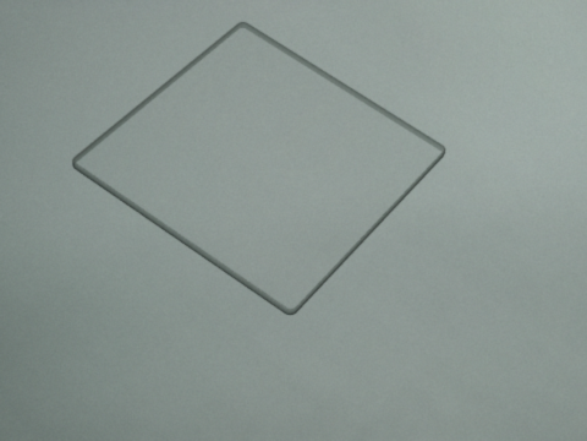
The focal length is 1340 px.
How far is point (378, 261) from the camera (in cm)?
24.1
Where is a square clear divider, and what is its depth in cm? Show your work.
Pixel: (318, 174)
Edge pixels: (157, 87), (370, 233)
Size in pixels = √((370 - 157)² + (233 - 87)²) = 258 px
Real size ≈ 5.1 cm
Depth = focal length · real size / size in pixels = 1340 · 5.1 / 258 = 26.5 cm
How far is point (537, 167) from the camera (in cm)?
26.1
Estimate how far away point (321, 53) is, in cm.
27.1
